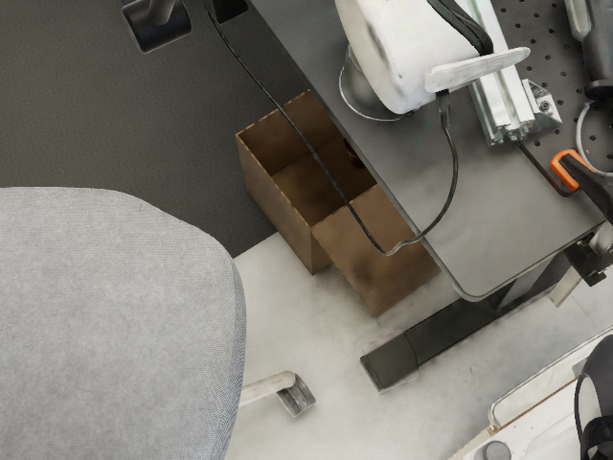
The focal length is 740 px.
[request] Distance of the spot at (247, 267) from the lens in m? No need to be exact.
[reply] About 1.4 m
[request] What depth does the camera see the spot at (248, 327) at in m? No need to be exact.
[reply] About 1.4 m
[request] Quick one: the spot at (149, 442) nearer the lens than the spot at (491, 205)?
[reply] No
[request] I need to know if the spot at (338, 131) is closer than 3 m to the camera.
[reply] Yes
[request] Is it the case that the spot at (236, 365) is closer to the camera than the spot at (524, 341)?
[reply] Yes
